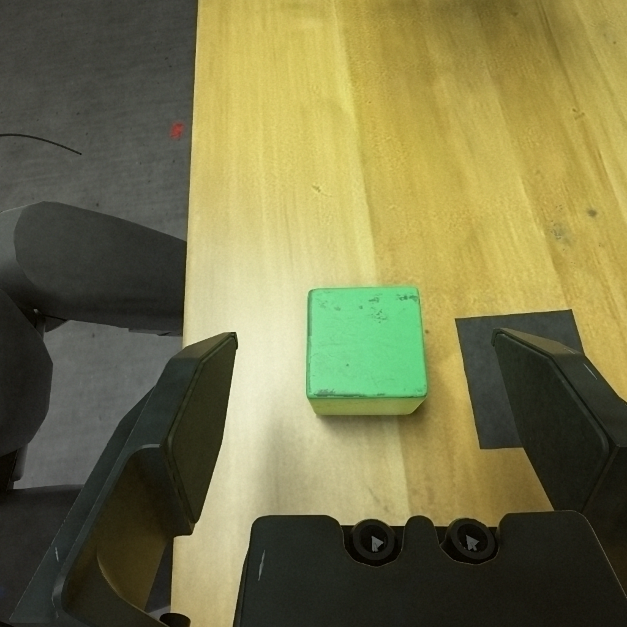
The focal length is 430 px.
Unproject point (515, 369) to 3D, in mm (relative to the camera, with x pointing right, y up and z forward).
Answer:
(52, -14, 109)

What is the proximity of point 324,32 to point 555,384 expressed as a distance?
25.9cm

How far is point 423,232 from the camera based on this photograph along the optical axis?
8.09 inches

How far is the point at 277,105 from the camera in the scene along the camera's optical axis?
0.243m

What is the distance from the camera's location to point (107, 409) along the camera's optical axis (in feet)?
3.245

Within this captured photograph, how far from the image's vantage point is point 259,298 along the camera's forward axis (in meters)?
0.199

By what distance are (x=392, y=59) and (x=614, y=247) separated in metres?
0.160

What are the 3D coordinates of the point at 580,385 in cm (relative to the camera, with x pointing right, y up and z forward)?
(5.3, -1.4, 8.5)

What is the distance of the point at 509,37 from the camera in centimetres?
24.9

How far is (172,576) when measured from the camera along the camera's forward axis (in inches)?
6.29

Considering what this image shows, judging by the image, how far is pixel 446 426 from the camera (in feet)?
0.564

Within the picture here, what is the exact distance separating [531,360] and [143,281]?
33.8 centimetres

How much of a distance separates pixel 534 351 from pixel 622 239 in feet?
0.455

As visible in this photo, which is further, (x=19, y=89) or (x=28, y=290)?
(x=19, y=89)

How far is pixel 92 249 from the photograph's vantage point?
1.132ft

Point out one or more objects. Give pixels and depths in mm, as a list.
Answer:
- green block (375, 371): 141 mm

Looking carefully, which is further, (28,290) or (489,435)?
(28,290)

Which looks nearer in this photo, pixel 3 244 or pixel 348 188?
pixel 348 188
